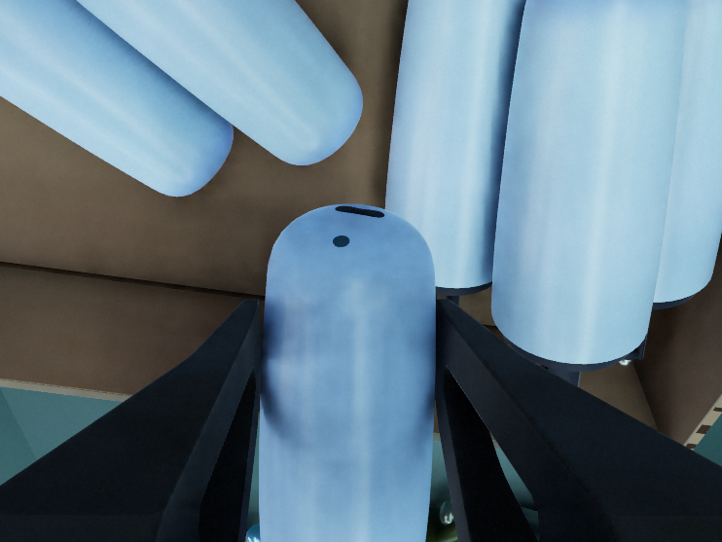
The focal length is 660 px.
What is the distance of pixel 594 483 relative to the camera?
0.072 meters

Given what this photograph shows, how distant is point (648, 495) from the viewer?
7.0cm

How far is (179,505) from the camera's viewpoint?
0.071 metres

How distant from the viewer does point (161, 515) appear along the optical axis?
0.064 meters

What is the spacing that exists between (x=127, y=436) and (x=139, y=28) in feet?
0.350

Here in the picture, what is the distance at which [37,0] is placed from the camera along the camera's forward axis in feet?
0.492

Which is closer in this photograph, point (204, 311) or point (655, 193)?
point (655, 193)

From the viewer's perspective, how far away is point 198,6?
0.145 meters

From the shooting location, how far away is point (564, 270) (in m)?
0.157

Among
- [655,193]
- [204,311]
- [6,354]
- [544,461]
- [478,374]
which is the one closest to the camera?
[544,461]

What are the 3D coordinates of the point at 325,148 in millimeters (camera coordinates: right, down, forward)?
(-10, -33, 175)

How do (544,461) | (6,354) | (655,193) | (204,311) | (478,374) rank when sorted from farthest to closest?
(204,311) → (6,354) → (655,193) → (478,374) → (544,461)

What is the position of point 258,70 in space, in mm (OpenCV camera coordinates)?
(-25, -49, 157)

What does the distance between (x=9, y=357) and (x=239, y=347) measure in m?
0.145

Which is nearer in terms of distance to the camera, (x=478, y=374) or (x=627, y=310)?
(x=478, y=374)

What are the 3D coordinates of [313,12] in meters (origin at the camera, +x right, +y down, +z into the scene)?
(-0.013, -0.073, 0.183)

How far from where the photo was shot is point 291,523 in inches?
5.49

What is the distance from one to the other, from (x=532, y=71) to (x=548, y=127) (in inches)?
0.49

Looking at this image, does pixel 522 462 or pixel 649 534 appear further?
pixel 522 462

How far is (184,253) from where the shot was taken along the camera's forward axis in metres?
0.239

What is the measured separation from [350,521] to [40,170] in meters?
0.159

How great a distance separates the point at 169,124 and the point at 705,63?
0.132 m

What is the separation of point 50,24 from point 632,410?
218 mm
